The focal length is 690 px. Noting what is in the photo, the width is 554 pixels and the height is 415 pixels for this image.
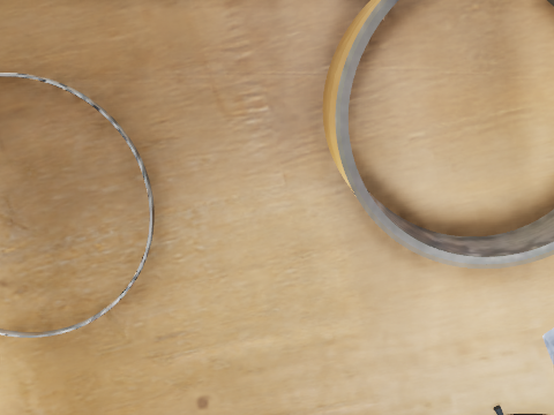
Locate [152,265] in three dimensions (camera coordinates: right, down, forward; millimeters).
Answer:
(-37, 17, 208)

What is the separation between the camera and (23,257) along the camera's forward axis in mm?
208

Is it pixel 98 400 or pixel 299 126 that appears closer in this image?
pixel 299 126

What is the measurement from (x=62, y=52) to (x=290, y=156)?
70 millimetres

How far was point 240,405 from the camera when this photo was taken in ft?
0.711

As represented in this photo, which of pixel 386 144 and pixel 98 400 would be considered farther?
pixel 98 400

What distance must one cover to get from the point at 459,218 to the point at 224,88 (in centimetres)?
7.8

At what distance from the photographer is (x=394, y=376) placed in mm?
213

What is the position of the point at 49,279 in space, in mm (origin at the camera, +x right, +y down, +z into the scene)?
(-69, 22, 210)

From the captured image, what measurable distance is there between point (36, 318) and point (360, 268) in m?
0.100

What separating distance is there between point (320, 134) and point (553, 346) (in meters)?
0.097

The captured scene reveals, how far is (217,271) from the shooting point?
20.7cm

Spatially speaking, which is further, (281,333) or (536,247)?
(281,333)

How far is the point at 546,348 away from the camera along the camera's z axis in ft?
0.689

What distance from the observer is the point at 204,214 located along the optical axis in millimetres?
204

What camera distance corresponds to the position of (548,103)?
0.194 meters

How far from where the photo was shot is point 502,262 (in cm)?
18.0
